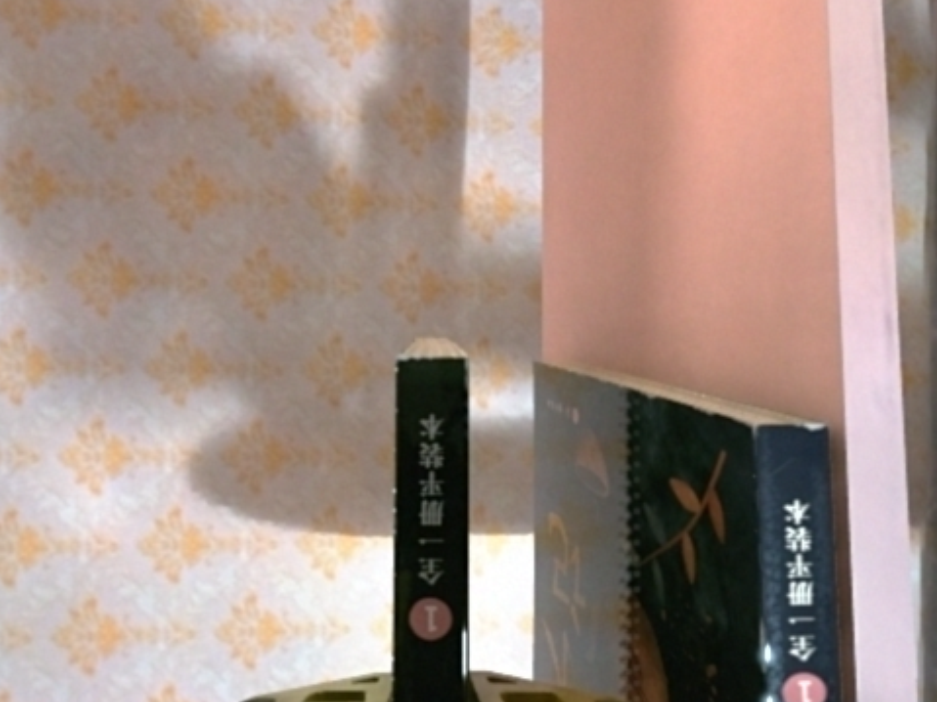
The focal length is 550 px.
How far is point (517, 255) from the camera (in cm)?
47.6
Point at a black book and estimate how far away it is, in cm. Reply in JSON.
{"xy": [419, 458], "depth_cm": 9.8}
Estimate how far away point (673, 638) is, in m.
0.133
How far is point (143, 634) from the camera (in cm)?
44.2
